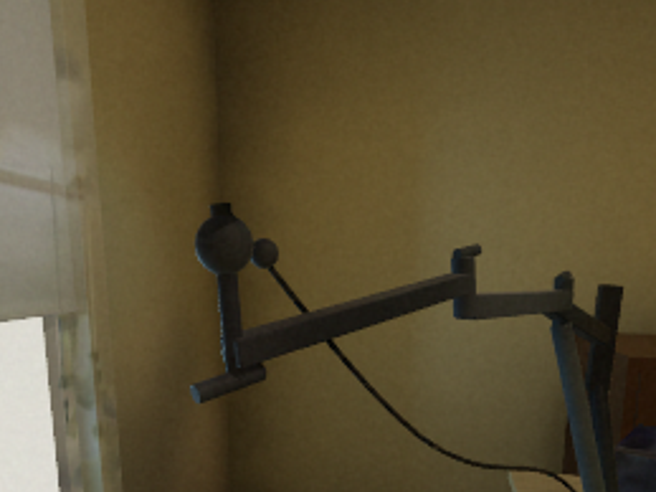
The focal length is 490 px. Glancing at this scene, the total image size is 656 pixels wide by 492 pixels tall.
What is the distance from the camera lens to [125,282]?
4.172 ft

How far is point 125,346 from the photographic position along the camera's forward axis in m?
1.244

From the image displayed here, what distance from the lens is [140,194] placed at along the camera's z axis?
138.9 cm

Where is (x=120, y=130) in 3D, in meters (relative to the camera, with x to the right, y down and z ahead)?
(-0.558, -0.265, 1.310)

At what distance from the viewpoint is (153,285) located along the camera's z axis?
1.422m

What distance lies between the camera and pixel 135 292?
1.319 metres

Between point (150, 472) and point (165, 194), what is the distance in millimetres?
855

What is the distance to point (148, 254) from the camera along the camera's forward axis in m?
1.406

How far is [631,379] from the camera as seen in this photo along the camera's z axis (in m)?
1.394

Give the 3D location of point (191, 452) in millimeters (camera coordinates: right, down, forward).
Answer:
(-510, 769, 1607)

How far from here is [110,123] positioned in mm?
1266

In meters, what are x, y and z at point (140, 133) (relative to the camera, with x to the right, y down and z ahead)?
(-0.545, -0.278, 1.416)

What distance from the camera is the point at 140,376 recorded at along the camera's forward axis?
130.8cm
